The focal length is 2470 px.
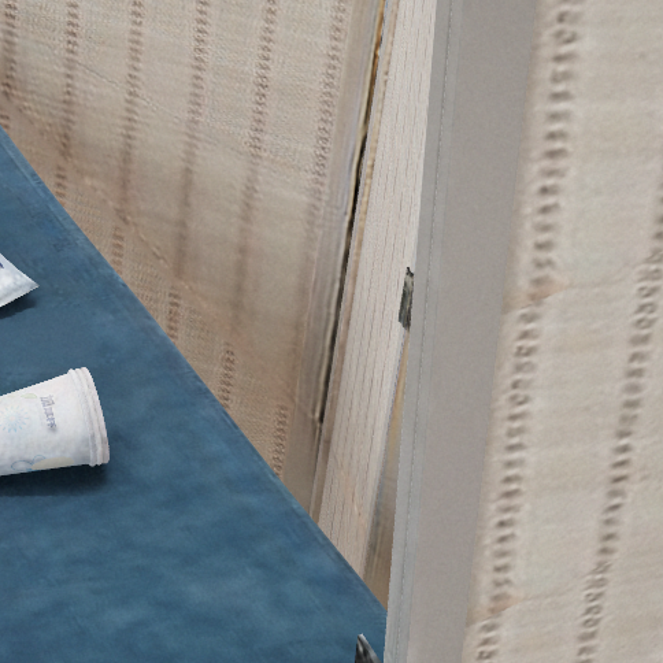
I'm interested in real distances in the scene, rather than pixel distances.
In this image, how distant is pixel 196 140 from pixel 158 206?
9.3 cm

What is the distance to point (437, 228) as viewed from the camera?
1213 mm

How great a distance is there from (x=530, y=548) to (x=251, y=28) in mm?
975

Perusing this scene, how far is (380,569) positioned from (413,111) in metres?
0.36

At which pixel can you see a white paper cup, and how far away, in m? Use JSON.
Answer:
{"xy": [58, 423], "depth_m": 1.763}

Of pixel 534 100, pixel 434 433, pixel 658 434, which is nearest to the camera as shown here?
pixel 534 100

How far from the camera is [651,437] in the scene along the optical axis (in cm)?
138.1

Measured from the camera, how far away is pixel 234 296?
8.028 ft

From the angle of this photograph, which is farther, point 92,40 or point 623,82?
point 92,40

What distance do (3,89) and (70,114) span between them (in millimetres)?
71

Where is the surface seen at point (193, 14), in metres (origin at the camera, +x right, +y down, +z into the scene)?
(-0.126, -0.291, 2.277)

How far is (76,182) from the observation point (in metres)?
2.43

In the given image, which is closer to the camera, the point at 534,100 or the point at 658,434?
the point at 534,100

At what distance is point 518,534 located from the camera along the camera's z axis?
1385 mm

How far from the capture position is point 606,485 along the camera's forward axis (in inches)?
54.71

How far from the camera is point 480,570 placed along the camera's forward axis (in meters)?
1.39

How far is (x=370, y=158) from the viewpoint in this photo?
2260 mm

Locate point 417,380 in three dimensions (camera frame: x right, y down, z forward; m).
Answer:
(0.044, 0.025, 1.277)
